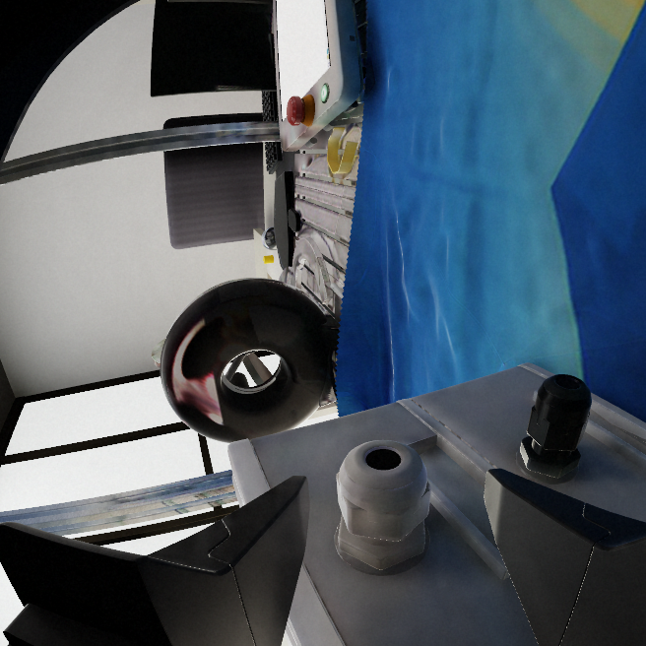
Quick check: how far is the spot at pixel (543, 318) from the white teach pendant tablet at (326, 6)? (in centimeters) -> 41 centimeters
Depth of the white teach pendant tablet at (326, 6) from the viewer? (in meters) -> 0.36 meters
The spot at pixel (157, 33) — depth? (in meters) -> 0.63 meters
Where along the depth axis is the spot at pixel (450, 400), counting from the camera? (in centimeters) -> 21 centimeters
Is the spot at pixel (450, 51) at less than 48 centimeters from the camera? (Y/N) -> Y
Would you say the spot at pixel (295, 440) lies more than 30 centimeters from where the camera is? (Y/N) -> N
